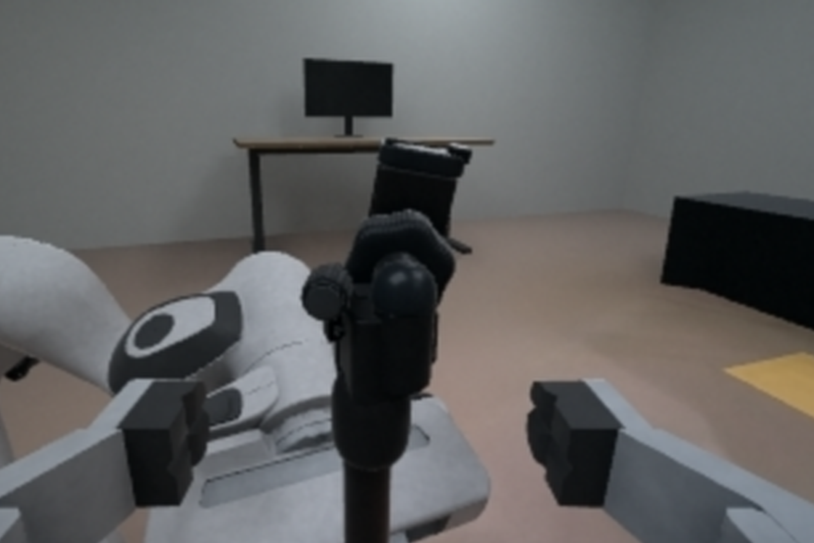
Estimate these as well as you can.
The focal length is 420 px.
Question: Figure out the distance from the fingertips to the black stand @ (385,350). Tell me briefly.
Answer: About 0.048 m from the black stand @ (385,350).

Question: What three-part shift, in the hand's frame, reaches the surface at (279,520)? Answer in a sentence.
Answer: Travel 0.046 m left, 0.149 m down and 0.099 m forward.

Question: Robot, how far forward along the gripper's axis is the surface at (364,350) from your fingertips? Answer in a sentence.
Answer: I'd say 0.045 m.

Question: Follow the gripper's pointing line: does it get within 0.03 m of the surface at (364,350)? Write 1 for yes and 0 for no.
Answer: 1

